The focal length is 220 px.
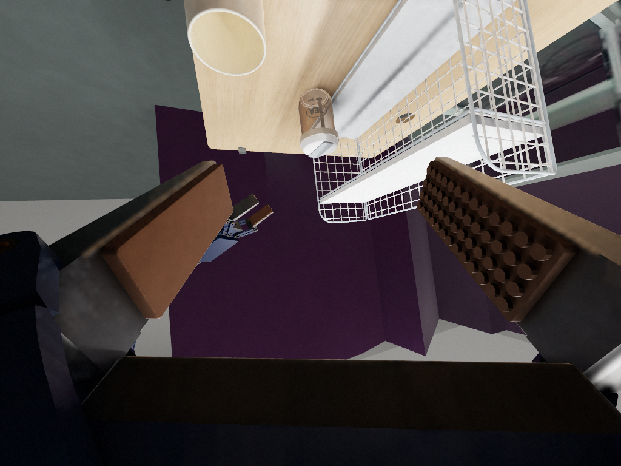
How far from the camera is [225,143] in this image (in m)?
0.625

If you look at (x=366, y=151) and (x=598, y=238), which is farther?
(x=366, y=151)

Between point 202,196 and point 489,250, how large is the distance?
0.261 feet

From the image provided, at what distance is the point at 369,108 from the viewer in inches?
20.12

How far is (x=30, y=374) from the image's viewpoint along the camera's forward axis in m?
0.017

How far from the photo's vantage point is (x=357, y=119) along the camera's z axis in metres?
0.549

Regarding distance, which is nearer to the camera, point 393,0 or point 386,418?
point 386,418

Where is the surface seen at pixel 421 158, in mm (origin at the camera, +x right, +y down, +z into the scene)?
(160, -107, 319)

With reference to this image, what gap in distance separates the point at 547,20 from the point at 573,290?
0.569 meters

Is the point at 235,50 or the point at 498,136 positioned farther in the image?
the point at 235,50

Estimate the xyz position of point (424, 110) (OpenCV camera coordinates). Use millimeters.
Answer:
(290, -312, 565)

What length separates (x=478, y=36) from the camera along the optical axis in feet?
1.195

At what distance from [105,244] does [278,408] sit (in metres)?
0.043

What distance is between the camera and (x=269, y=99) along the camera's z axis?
46.3cm

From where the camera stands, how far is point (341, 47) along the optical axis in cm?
35.7

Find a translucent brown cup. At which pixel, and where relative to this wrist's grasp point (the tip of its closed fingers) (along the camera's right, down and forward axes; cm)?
[316, 103], offset (0.7, -22.7, 33.5)

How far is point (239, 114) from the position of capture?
50.3 centimetres

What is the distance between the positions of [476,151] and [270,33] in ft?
1.127
